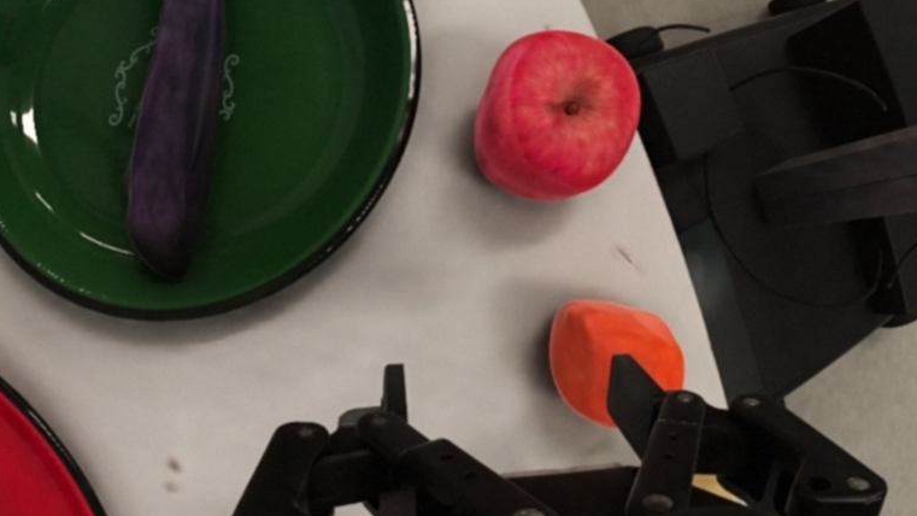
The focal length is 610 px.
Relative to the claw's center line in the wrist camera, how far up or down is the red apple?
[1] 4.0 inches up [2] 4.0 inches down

1

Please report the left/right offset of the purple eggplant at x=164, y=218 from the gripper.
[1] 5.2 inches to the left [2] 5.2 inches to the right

1

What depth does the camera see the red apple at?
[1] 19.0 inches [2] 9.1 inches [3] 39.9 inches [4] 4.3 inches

2

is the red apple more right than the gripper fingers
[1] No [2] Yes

2

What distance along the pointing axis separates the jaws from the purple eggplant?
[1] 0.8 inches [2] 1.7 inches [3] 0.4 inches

2

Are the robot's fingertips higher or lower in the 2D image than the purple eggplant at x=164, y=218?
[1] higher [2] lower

2

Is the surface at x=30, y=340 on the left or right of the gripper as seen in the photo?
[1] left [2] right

1

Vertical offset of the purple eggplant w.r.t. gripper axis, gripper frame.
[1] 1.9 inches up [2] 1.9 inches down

1

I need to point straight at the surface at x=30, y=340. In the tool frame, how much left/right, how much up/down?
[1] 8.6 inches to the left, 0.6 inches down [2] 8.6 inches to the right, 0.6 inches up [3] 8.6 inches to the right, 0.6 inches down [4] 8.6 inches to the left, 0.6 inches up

1

